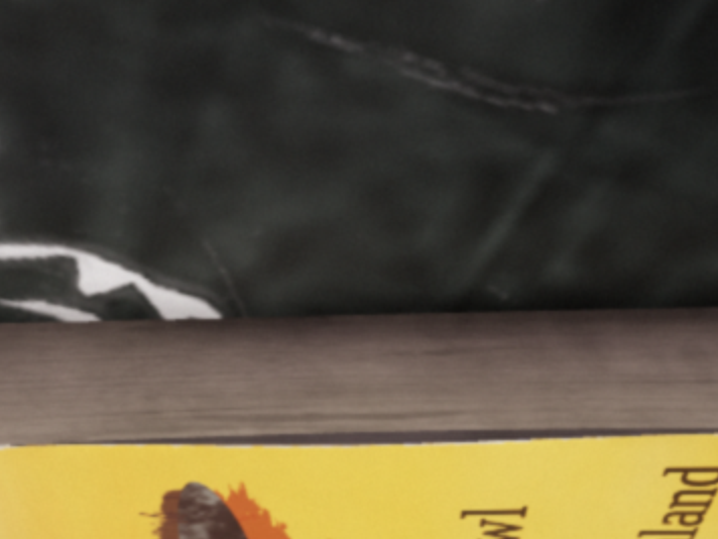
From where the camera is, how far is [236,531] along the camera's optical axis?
5.43 inches

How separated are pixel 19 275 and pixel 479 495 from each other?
0.215 ft

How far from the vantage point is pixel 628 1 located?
0.103 m

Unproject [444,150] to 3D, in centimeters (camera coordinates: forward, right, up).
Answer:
(11.7, 1.0, 1.4)

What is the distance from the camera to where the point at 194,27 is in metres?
0.104

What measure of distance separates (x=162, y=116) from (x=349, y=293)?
0.118ft

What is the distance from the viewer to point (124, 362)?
13.0cm

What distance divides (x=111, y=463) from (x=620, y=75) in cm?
7.5

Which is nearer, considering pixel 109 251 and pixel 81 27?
pixel 81 27

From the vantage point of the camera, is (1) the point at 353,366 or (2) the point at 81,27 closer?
(2) the point at 81,27

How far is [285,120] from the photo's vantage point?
113mm

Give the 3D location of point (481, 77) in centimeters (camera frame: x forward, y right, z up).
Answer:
(11.0, 1.3, 2.1)

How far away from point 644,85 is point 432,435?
48 mm

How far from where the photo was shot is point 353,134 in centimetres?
11.5

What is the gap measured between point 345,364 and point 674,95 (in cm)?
5.1

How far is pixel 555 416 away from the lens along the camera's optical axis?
4.91 inches

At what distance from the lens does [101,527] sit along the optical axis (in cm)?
13.6

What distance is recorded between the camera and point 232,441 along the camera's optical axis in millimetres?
125

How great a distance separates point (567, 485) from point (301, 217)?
4.9 cm

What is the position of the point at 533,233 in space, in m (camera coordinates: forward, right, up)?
(0.127, 0.022, 0.005)
